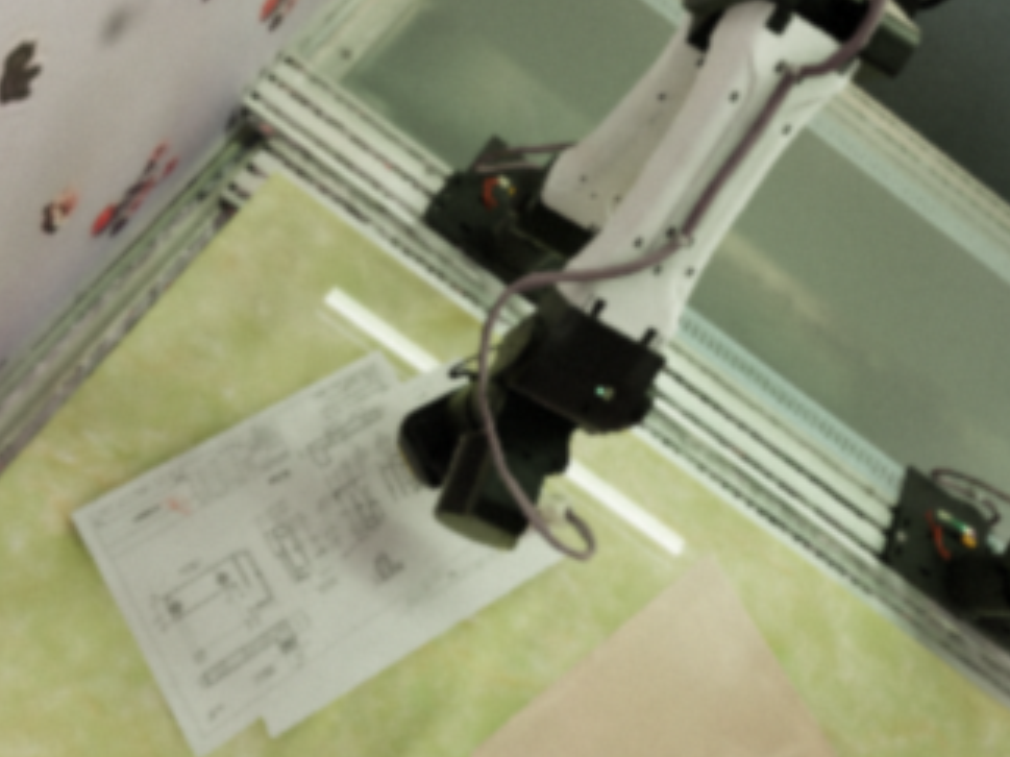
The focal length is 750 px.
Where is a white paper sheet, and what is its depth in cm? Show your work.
Location: (157, 552)
Edges: (225, 431), (344, 653)
Size in pixels = √((344 - 225)² + (653 - 431)²) = 252 px
Physical size ≈ 20.7 cm
Distance from the camera = focal length × physical size / size in pixels = 750 × 20.7 / 252 = 61.6 cm
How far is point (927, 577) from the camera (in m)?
0.801
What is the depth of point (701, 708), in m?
0.692
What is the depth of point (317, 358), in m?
0.695
